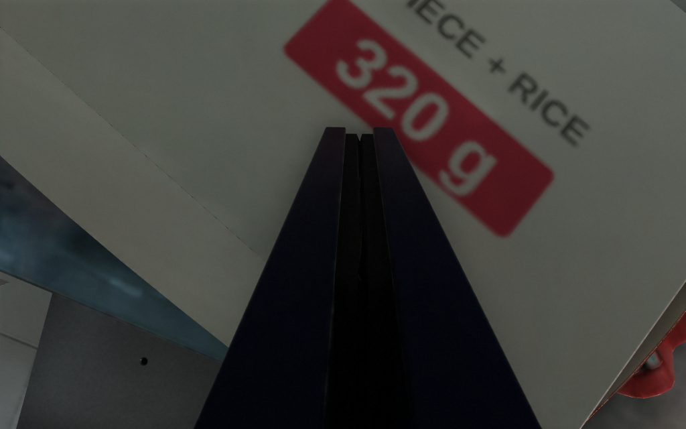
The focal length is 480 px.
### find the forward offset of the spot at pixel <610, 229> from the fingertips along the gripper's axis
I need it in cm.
0.8 cm along the approach axis.

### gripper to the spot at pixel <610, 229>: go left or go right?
I'd say right.

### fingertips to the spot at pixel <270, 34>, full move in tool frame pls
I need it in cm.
The gripper should go 1.9 cm to the left, 2.8 cm up and 2.4 cm forward.

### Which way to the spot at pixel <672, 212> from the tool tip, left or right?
Hmm, right.

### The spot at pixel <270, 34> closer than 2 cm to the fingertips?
No.

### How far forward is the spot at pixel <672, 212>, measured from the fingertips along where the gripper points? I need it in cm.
About 1.1 cm along the axis.

